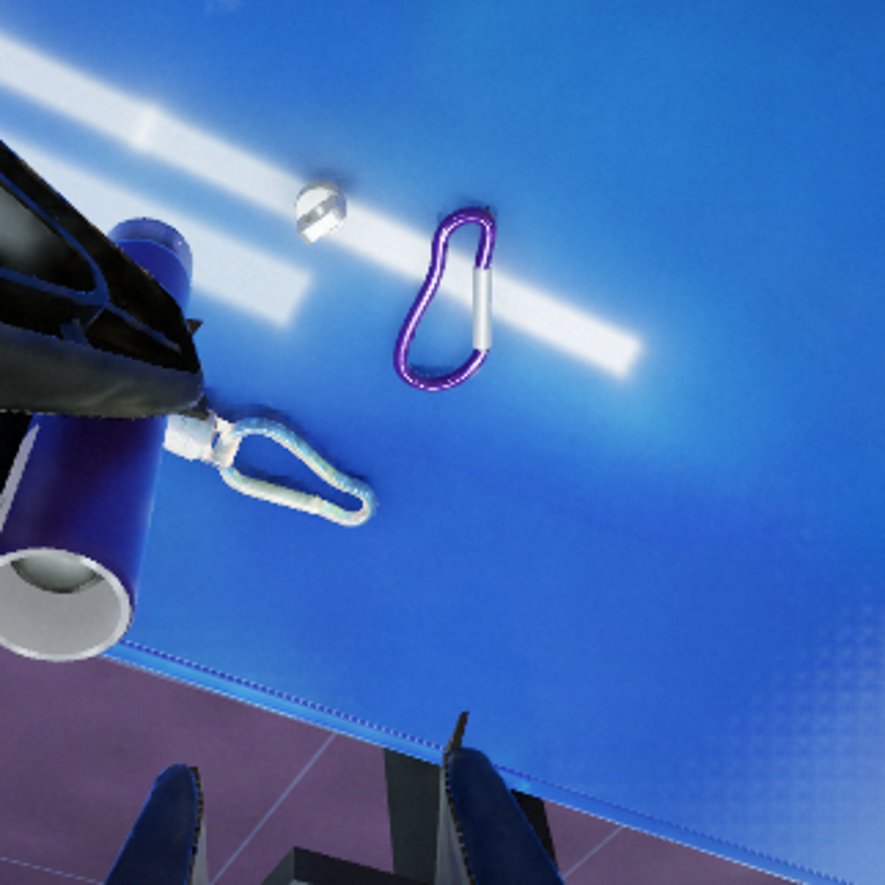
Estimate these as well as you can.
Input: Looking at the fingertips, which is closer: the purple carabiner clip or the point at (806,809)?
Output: purple carabiner clip
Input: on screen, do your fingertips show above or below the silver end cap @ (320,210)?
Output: below
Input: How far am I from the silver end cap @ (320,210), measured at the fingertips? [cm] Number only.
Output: 13.2
